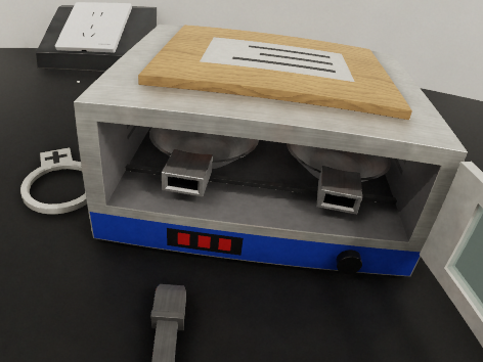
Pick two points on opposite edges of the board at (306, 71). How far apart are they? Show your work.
Real size ≈ 14.7 cm
Opposite edges: (158, 53), (394, 83)
Size in pixels = √((394 - 158)² + (83 - 53)²) = 238 px
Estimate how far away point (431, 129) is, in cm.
20.4
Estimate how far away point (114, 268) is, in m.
0.229
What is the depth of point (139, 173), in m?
0.255
